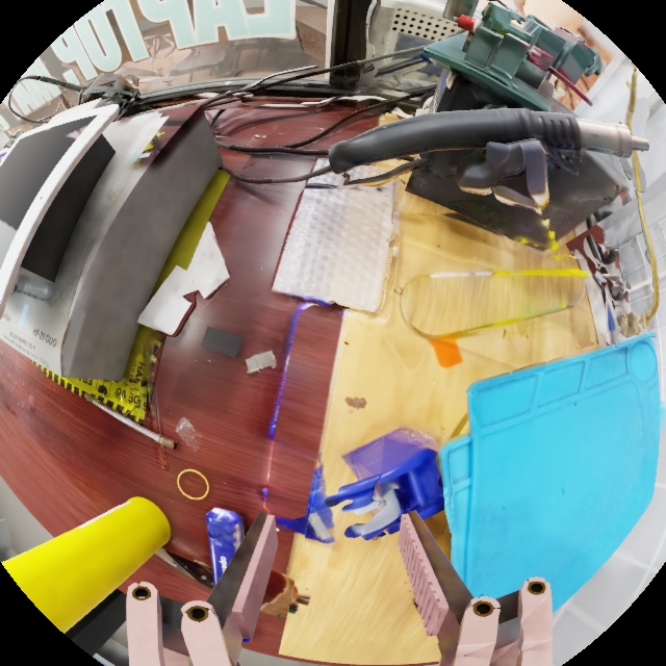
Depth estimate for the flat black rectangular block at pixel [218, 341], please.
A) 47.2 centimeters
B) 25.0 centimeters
B
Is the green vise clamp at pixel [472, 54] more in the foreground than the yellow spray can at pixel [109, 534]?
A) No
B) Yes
B
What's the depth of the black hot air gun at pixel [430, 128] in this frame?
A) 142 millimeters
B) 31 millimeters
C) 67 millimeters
A
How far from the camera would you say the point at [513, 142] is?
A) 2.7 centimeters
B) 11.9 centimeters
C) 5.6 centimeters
B
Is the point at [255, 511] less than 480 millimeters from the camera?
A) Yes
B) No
A
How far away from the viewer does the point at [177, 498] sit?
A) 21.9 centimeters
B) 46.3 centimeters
A
